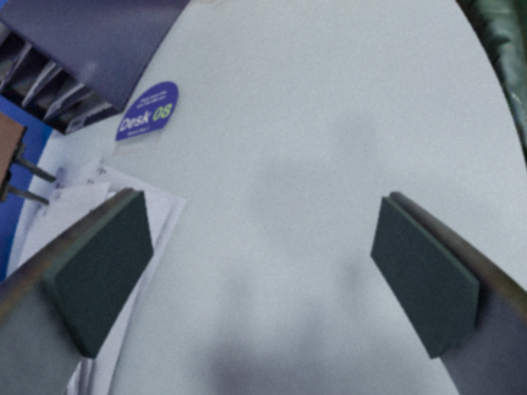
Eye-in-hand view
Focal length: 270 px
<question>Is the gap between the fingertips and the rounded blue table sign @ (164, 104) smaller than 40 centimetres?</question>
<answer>yes</answer>
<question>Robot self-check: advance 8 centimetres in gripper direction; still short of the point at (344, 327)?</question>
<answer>no</answer>
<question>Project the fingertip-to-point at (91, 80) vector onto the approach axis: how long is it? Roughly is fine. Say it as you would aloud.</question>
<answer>twenty-nine centimetres</answer>
